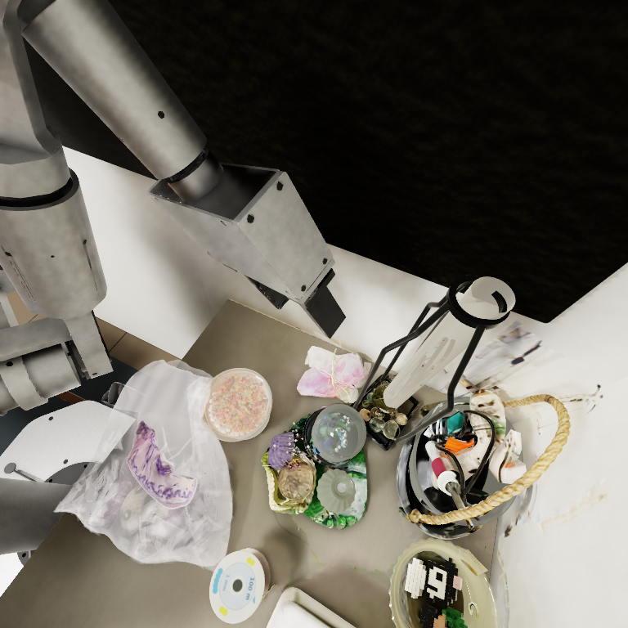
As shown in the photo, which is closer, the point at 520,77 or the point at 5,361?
the point at 520,77

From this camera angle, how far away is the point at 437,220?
0.960ft

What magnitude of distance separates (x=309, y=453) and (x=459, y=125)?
17.71 inches

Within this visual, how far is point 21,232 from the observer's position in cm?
17.0

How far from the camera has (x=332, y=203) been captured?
33.1cm

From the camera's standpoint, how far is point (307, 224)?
20.9cm

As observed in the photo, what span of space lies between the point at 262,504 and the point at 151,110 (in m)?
0.496

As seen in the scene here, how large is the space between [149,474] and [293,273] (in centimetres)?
39.3

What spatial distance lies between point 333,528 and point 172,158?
49.9 centimetres

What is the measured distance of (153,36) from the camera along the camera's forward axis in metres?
0.275

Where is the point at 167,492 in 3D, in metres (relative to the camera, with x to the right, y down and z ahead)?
(-0.200, 0.243, 0.428)

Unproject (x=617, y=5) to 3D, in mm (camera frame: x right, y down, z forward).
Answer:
(151, -153, 156)

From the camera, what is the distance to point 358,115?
25.1 cm

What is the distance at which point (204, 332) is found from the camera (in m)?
0.621

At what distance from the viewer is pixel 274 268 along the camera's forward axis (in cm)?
20.3

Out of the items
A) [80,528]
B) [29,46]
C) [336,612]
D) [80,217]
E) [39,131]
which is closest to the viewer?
[39,131]

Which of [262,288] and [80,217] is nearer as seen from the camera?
[80,217]
